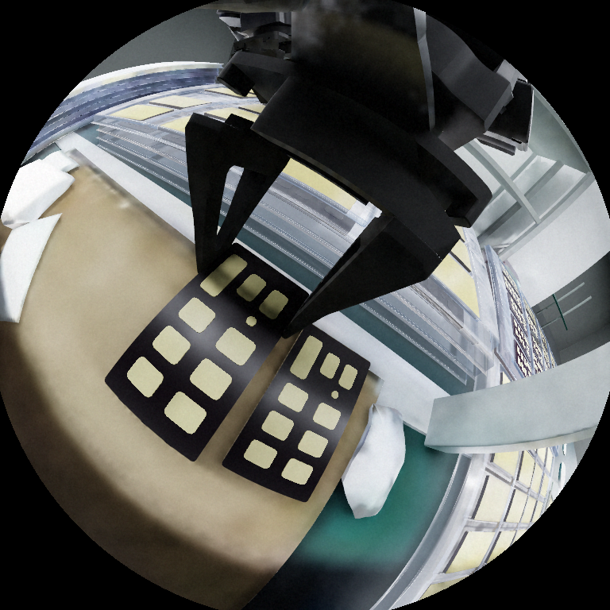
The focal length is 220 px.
Is it the grey post @ (455, 430) or the clear plastic tray @ (453, 303) that's farther from the camera?
The clear plastic tray.
Could you check if the spot at pixel (140, 310) is closer to the camera than 20 cm? Reply YES or NO.
YES.
Between the clear plastic tray @ (453, 303) and the grey post @ (455, 430), how far is it? (Unit: cm)
About 10.3 cm.
closer to camera: the spot at pixel (128, 362) or the spot at pixel (298, 375)?
The spot at pixel (128, 362).
please estimate depth for the spot at pixel (306, 372)
(Unit: cm)
About 12.6 cm.
How far is the spot at pixel (140, 310) from the spot at pixel (255, 330)? (Unit: cm)
About 8.1 cm.
I want to know how far the spot at pixel (263, 476) is from the camera. (Unit: cm)
About 9.0 cm.
